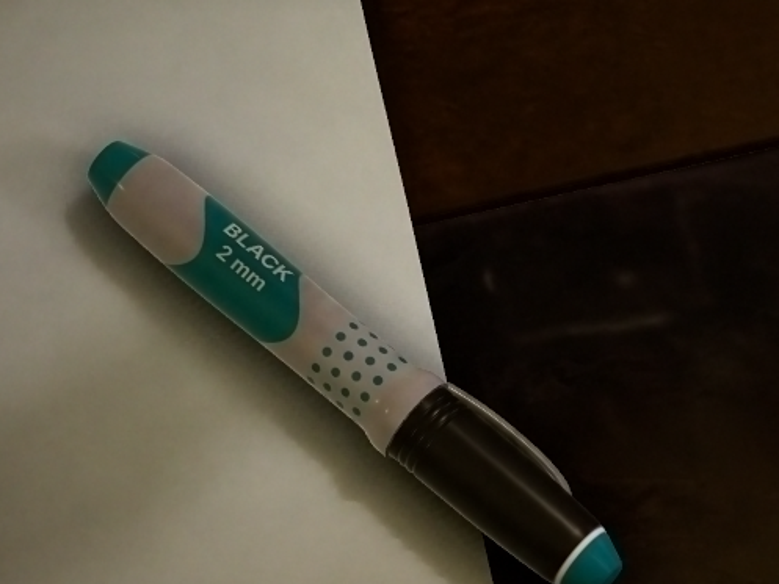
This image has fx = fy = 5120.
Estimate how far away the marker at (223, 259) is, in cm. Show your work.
Physical span ~ 8.6 cm
Opposite edges: (98, 154), (409, 414)
Span in pixels = sqrt((409 - 98)**2 + (414 - 154)**2) = 405 px
Distance from the camera = focal length * physical span / span in pixels = 5120 * 8.6 / 405 = 108.7 cm
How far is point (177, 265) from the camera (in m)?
1.048
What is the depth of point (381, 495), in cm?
104.9
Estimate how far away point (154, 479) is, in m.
1.048
